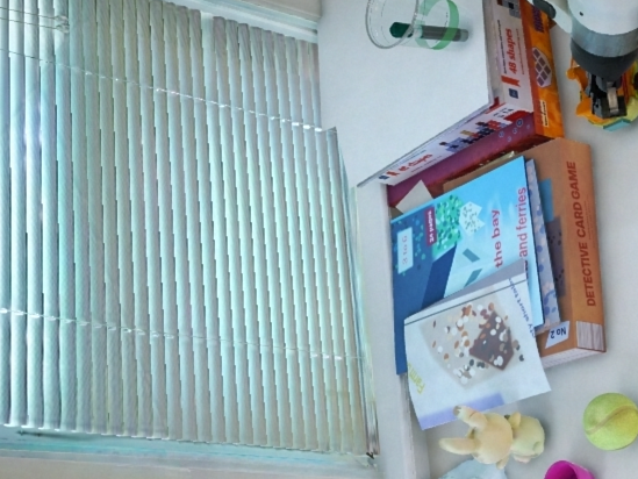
camera to the picture booklet at (485, 351) distance pls
[A] 186 centimetres [B] 116 centimetres [C] 45 centimetres [D] 72 centimetres
[A] 186 centimetres

Give the depth of the blue booklet at (446, 256) relative to the camera.
[A] 195 centimetres [B] 667 centimetres [C] 1236 centimetres [D] 360 centimetres
[A] 195 centimetres

whats closer to the camera the point at (298, 5) or the point at (599, 369)
[A] the point at (599, 369) [B] the point at (298, 5)
[A] the point at (599, 369)

What depth does the camera see the point at (424, 98) at?
[A] 61 centimetres [B] 109 centimetres [C] 193 centimetres
[C] 193 centimetres

What distance separates the point at (431, 120) from the camera?
[A] 192 centimetres [B] 326 centimetres
[A] 192 centimetres

What distance separates the point at (366, 305) from the picture booklet at (485, 351)?
[A] 13 centimetres [B] 45 centimetres [C] 24 centimetres
[C] 24 centimetres

What's the camera depth reading for the point at (439, 435)?
[A] 423 centimetres [B] 200 centimetres [C] 95 centimetres
[B] 200 centimetres

